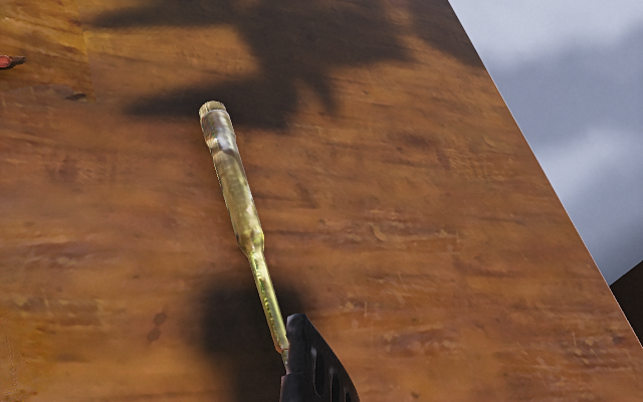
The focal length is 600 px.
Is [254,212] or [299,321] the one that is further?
[254,212]

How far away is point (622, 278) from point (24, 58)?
1678mm

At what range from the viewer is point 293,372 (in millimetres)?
77

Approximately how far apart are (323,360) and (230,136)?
0.21 m

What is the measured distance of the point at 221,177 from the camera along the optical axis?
0.898ft

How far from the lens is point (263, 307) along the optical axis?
9.54 inches

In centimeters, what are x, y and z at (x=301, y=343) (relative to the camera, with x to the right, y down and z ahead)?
(-0.3, 1.9, 7.9)

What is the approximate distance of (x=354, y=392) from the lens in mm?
93

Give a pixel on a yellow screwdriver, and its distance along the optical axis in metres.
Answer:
(224, 165), 0.274 metres

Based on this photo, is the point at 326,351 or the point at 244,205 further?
the point at 244,205

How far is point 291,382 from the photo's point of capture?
2.94 inches

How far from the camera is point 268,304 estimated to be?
0.790ft

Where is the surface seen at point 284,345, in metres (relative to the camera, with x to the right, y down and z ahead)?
(-0.014, 0.055, 0.232)

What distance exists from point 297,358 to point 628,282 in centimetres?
175.8

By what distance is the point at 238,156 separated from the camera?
0.28 m

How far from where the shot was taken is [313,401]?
3.02 inches

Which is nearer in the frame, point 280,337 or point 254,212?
point 280,337
